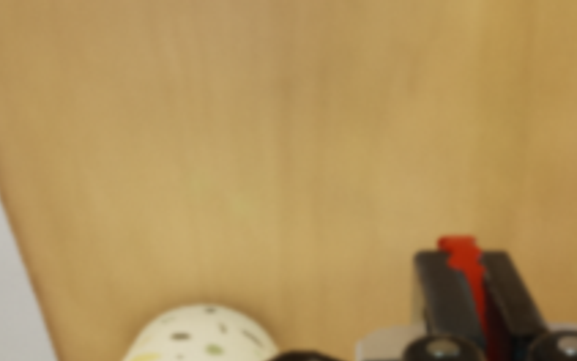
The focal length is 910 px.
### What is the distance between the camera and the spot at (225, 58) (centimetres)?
30.8 cm

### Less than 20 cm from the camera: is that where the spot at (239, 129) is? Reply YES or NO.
NO

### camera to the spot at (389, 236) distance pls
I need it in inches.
12.8 in

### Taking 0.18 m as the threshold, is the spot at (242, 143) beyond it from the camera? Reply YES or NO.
YES

